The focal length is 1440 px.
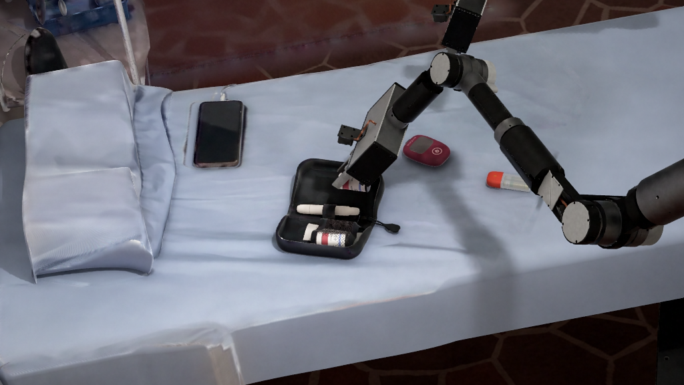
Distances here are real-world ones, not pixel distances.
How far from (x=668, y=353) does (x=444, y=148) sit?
556 mm

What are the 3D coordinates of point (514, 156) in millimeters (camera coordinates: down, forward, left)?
(-51, 2008, -240)

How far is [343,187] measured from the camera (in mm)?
2338

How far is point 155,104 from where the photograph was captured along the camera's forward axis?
8.686 ft

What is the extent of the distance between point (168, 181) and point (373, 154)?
462 millimetres

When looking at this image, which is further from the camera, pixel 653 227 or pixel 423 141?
pixel 423 141

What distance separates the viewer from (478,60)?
2.163m

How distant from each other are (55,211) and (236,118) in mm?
433

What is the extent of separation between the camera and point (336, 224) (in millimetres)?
2367

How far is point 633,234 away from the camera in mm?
1936

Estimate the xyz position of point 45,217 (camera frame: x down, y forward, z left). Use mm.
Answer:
(40, 2285, 470)

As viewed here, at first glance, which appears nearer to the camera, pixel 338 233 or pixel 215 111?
pixel 338 233

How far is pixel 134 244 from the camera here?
2290 mm

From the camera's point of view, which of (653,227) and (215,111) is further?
(215,111)

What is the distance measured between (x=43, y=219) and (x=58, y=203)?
0.118 feet

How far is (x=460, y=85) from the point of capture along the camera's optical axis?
214.0 cm

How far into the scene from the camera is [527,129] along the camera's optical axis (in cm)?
202.7
